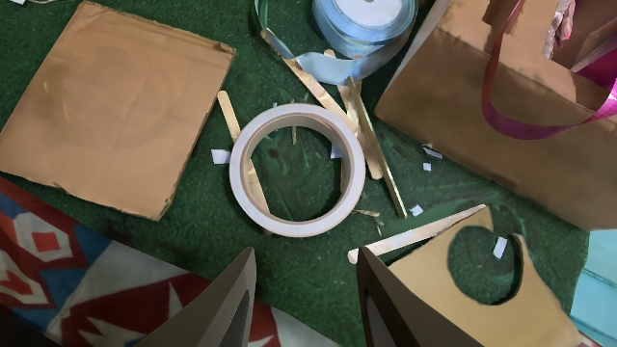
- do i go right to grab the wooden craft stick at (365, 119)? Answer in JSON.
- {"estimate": true}
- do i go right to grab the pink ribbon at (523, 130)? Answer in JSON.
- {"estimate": true}
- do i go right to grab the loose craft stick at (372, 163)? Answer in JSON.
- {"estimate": true}
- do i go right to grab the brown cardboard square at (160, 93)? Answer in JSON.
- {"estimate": false}
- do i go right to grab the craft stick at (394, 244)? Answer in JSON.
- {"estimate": true}
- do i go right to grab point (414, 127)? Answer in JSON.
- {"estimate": true}
